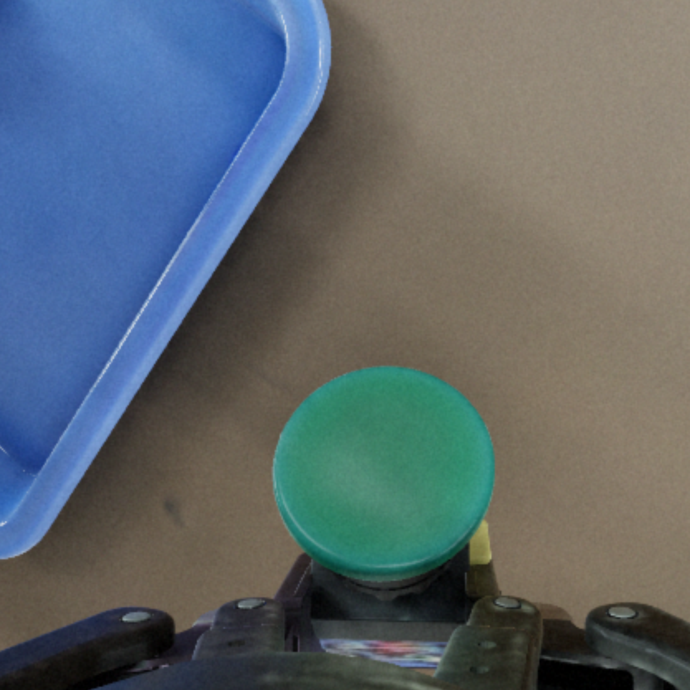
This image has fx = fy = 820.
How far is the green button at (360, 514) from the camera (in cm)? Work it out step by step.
Actual span ≈ 3.3 cm
Edges: (279, 511), (484, 521)
Span in the image = √((484 - 279)² + (521 - 511)²) = 205 px
Depth = focal length · actual span / span in the image = 820 · 3.3 / 205 = 13.2 cm
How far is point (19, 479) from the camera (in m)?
0.337
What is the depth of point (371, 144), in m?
0.281
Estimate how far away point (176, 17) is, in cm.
29.9
